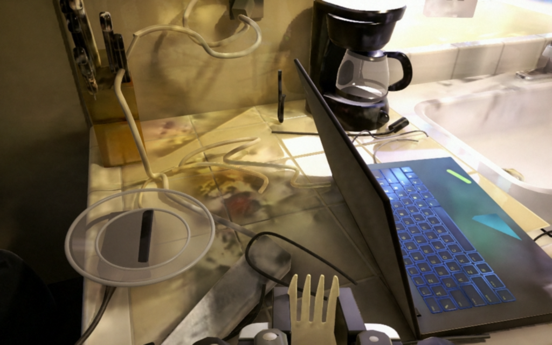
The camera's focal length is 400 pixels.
[request] Looking at the gripper, is the clear plastic plate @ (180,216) off to its left or its right?
(A) right
(B) left
[reply] B
[request] In which lateral direction, left or right, does the black rectangular bar sit relative to the gripper?
(A) left
(B) right
[reply] A
[request] If the gripper moves 26 centimeters in the direction it points, is it still short of the black rectangular bar, or not?
(A) No
(B) Yes
[reply] B
